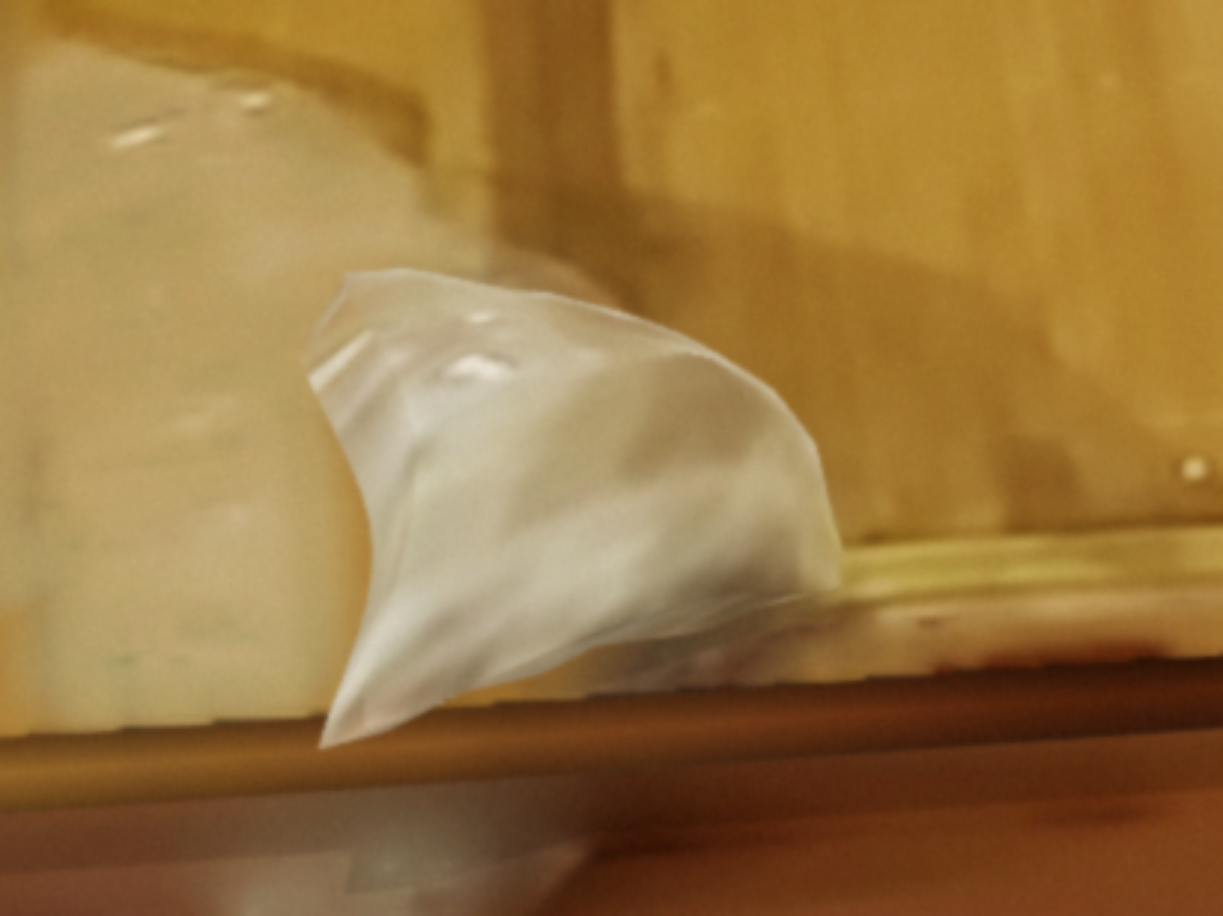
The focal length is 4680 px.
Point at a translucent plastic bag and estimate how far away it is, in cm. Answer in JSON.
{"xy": [660, 496], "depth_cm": 68.2}
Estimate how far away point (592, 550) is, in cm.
67.9
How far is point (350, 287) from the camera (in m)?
0.719
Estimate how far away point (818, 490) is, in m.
0.694
